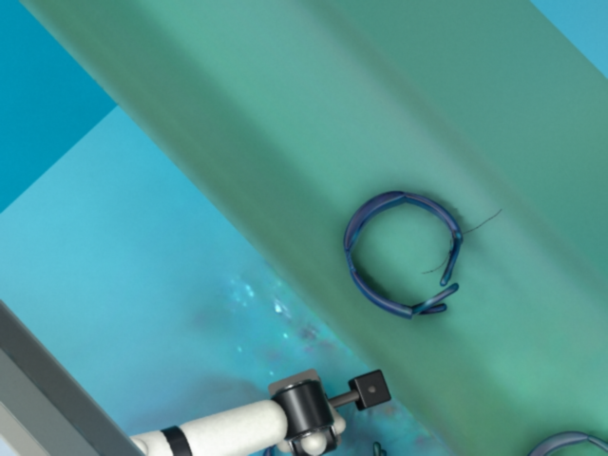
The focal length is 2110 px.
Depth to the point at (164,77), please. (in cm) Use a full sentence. The depth of the point at (164,77) is 285 cm.
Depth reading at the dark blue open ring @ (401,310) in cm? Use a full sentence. From the viewpoint of this photo, the dark blue open ring @ (401,310) is 274 cm away.
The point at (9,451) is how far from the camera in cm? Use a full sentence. The distance between the camera and the point at (9,451) comes out to 352 cm.
